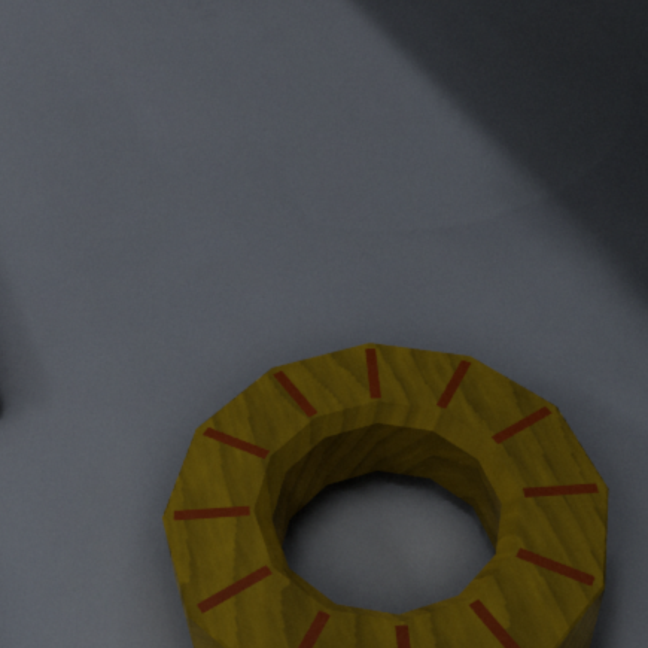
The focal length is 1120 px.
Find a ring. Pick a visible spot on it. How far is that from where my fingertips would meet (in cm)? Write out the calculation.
Where the fingertips would meet: pixel (386, 643), depth ≈ 10.1 cm
Ring: pixel (233, 467), depth ≈ 13.8 cm
Ahead = object depth - fingertip depth = 13.8 - 10.1 = 3.7 cm
Right of the fingertips ≈ -1.8 cm
Down from the fingertips ≈ -1.0 cm
Straight-line distance = √(ahead² + right² + down²) = √(3.7² + (-1.8)² + (-1.0)²) = 4.2 cm
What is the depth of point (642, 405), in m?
0.164
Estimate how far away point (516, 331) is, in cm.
17.5
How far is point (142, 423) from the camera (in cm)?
16.2
